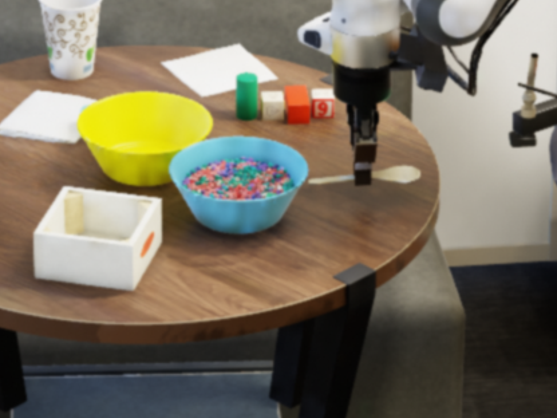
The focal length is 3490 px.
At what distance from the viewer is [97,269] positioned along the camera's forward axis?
14.093 ft

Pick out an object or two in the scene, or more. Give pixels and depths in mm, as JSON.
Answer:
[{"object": "white box", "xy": [93, 237], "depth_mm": 4284}, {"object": "yellow bowl", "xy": [145, 138], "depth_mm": 4628}, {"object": "white napkin", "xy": [40, 125], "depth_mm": 4664}, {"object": "white patterned paper cup", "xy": [68, 40], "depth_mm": 4772}]

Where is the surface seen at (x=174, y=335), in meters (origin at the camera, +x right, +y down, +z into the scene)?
(-0.126, 0.154, 4.240)

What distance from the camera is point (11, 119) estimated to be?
4674 mm

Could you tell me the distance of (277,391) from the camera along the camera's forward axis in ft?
16.265

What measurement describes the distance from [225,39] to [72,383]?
2.762 feet

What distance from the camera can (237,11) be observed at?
561.6cm

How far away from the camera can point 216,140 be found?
177.58 inches

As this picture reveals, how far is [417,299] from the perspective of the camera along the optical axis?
17.535 feet

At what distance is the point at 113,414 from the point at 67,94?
48.6 centimetres

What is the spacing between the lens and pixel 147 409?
4943 millimetres

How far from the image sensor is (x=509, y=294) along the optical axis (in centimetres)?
620.4

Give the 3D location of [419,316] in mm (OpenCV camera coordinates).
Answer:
(216, 165, 5327)

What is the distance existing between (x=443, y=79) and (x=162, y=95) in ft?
1.448
